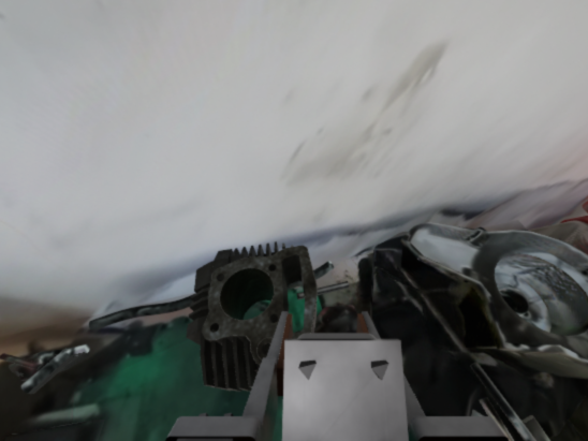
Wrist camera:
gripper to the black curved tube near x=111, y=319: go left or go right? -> Left.
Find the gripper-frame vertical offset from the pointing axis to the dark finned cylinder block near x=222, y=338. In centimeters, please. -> Down 5.4 cm.
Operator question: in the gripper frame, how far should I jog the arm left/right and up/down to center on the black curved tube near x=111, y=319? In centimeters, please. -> Left 27.2 cm, then down 8.9 cm.
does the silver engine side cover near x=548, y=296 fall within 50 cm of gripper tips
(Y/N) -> Y.
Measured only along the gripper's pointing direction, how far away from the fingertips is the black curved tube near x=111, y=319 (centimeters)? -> ~15.0 cm.
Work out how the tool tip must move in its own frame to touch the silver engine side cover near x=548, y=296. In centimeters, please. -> Right 25.9 cm, then down 4.0 cm, then forward 11.5 cm.
